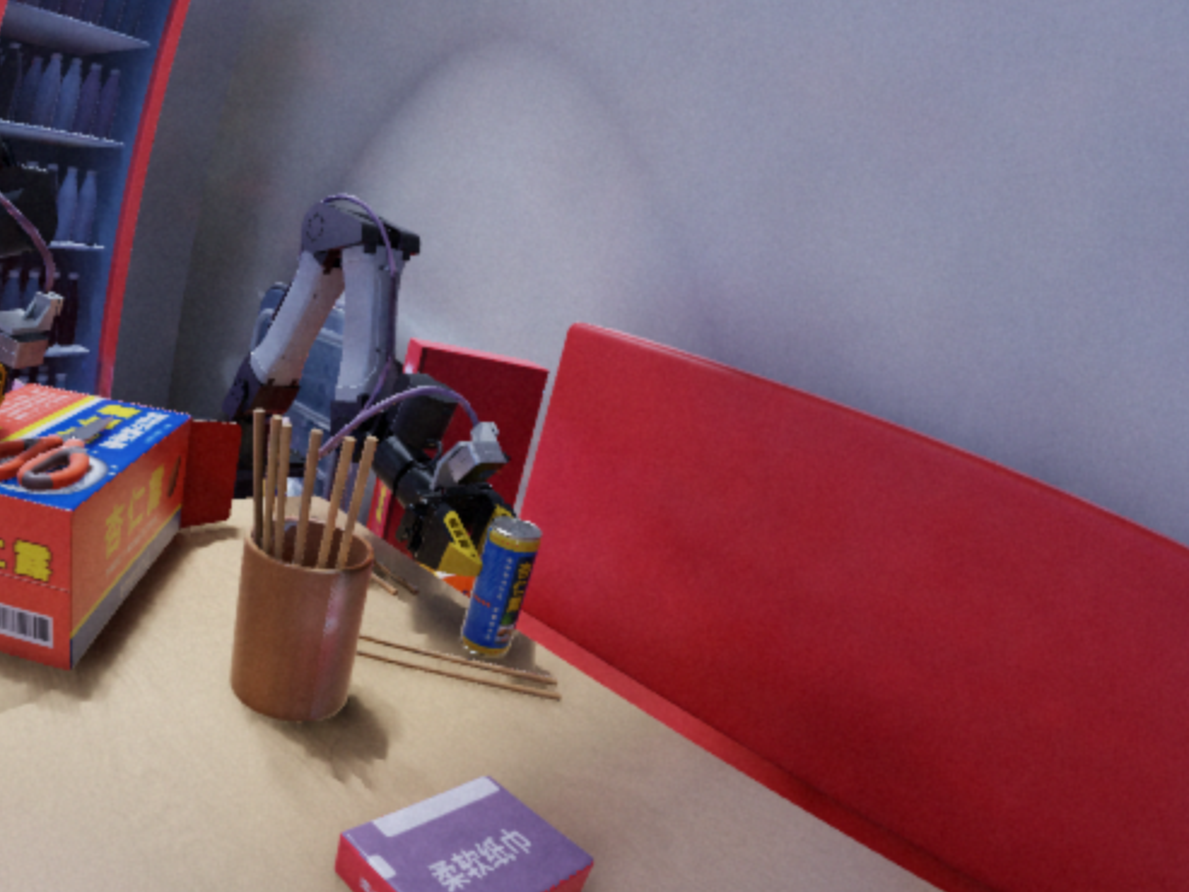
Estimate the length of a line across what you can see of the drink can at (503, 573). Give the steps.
Real size ≈ 13.9 cm
Endpoints: (480, 655), (519, 518)
Apparent size = √((519 − 480)² + (655 − 518)²) = 142 px
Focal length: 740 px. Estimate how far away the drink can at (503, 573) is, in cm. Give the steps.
Depth = focal length × real size ÷ apparent size = 740 × 13.9 ÷ 142 = 72.4 cm
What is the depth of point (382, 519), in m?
1.516
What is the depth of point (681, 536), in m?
1.277
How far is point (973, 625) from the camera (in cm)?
92.2
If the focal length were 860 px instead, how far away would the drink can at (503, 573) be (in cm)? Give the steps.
Depth = focal length × real size ÷ apparent size = 860 × 13.9 ÷ 142 = 84.2 cm
